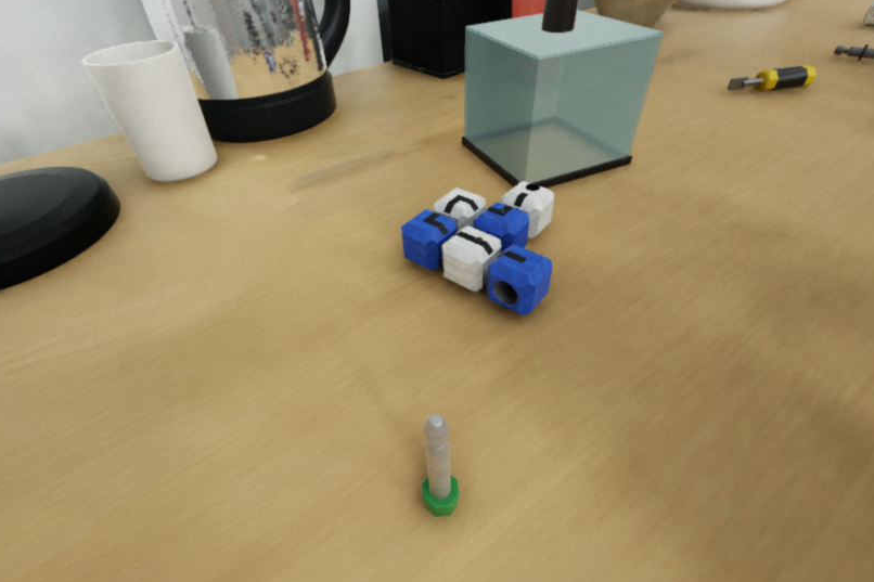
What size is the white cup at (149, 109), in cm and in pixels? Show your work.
True span ≈ 11.6 cm
Opposite edges: (126, 44), (174, 180)
Span in pixels = √((174 − 126)² + (180 − 44)²) = 144 px
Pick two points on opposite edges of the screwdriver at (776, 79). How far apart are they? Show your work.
True span ≈ 8.7 cm
Opposite edges: (728, 84), (816, 75)
Span in pixels = √((816 − 728)² + (84 − 75)²) = 88 px
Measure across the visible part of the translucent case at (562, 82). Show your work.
True span ≈ 13.8 cm
Opposite edges: (465, 80), (649, 85)
Span in pixels = √((649 − 465)² + (85 − 80)²) = 184 px
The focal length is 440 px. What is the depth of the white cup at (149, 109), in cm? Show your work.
Depth = focal length × true span ÷ span in pixels = 440 × 11.6 ÷ 144 = 35.4 cm
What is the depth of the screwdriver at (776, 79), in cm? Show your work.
Depth = focal length × true span ÷ span in pixels = 440 × 8.7 ÷ 88 = 43.5 cm
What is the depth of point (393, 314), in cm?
24.9
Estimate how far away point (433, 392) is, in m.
0.209
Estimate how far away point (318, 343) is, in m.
0.236
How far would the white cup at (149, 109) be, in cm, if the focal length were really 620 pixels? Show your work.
Depth = focal length × true span ÷ span in pixels = 620 × 11.6 ÷ 144 = 49.9 cm
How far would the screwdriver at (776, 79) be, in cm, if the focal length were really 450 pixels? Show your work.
Depth = focal length × true span ÷ span in pixels = 450 × 8.7 ÷ 88 = 44.5 cm
